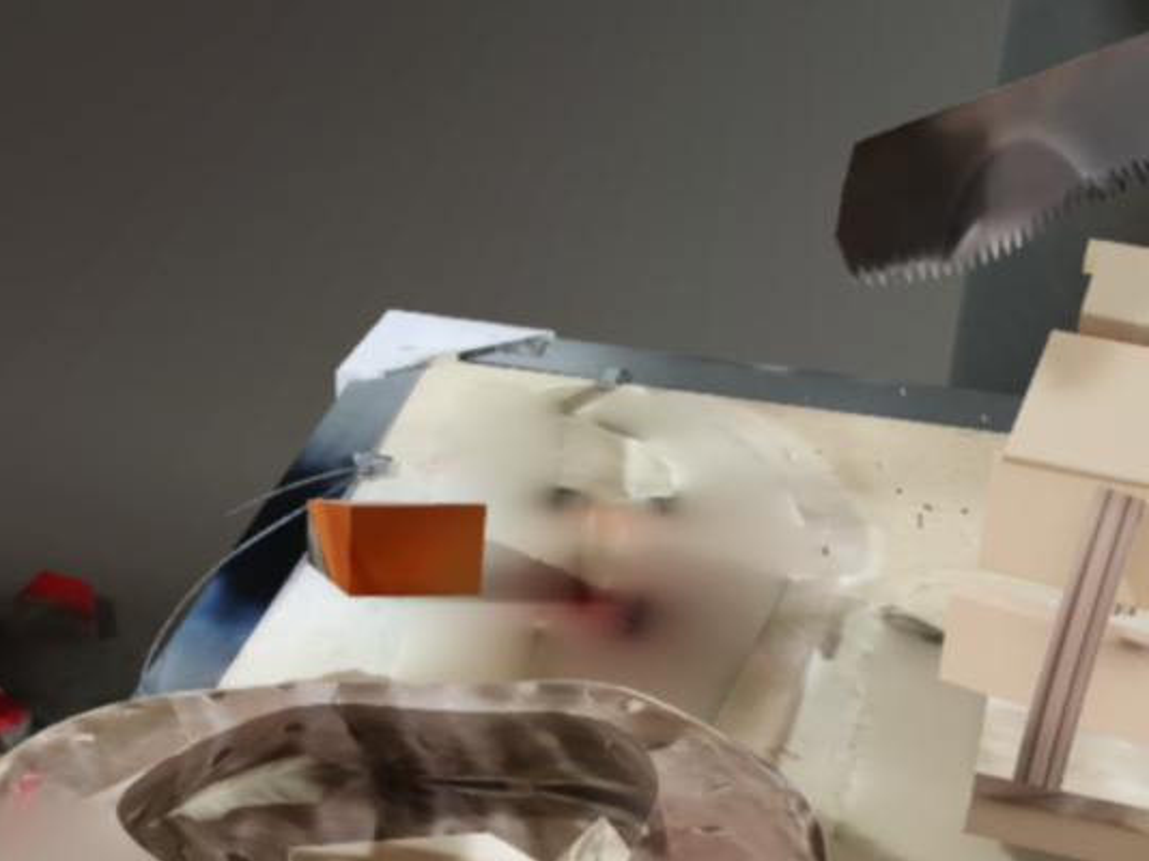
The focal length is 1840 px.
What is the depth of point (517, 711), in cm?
69.4
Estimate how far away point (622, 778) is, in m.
0.711
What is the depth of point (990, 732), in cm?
75.3
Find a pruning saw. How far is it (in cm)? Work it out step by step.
Pixel: (1025, 166)
Opposite edges: (977, 96), (1030, 239)
Size in pixels = √((1030 − 977)² + (239 − 96)²) = 153 px
Physical size ≈ 5.6 cm
Depth = focal length × physical size ÷ size in pixels = 1840 × 5.6 ÷ 153 = 67.3 cm
